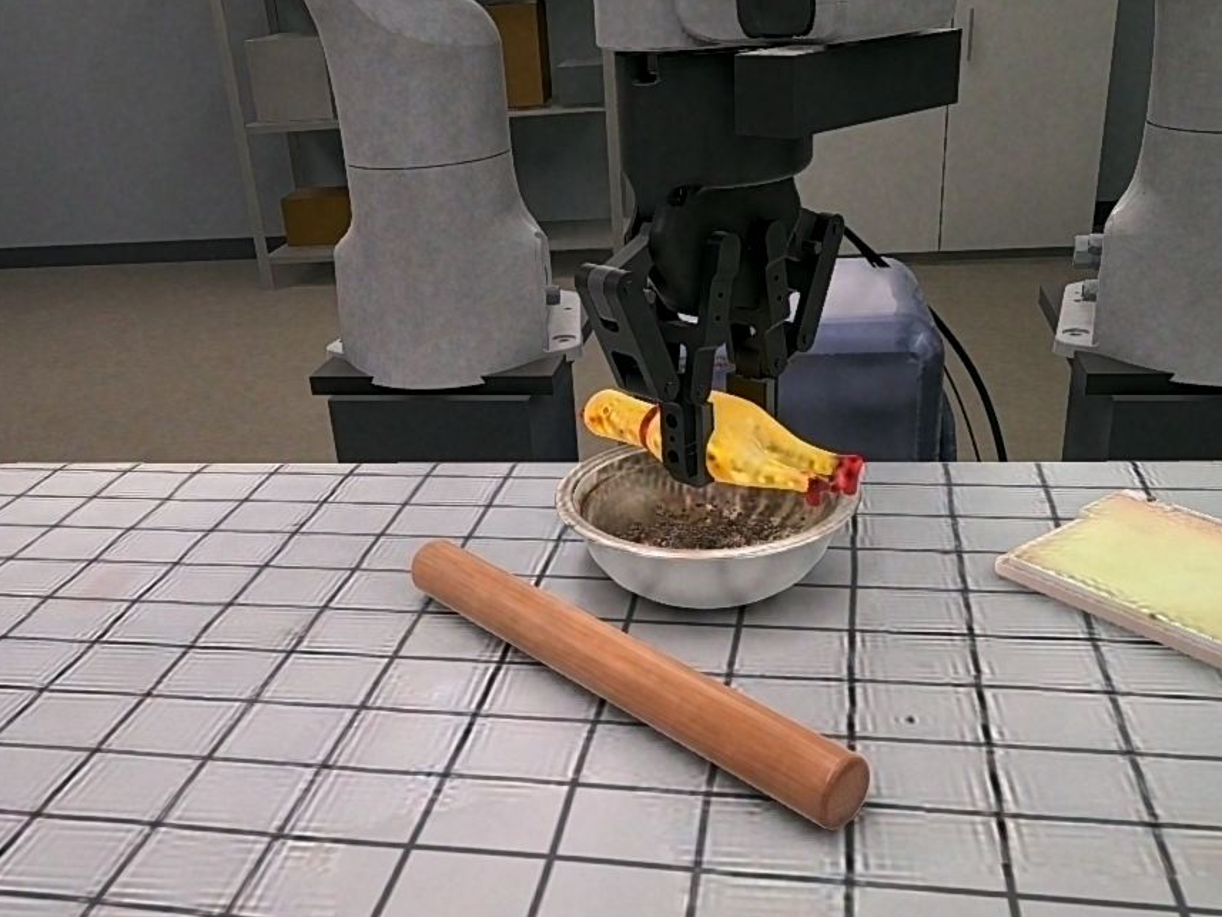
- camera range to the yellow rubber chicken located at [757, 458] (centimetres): 50.0
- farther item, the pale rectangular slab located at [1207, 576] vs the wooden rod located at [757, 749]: pale rectangular slab
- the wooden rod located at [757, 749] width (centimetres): 2.6
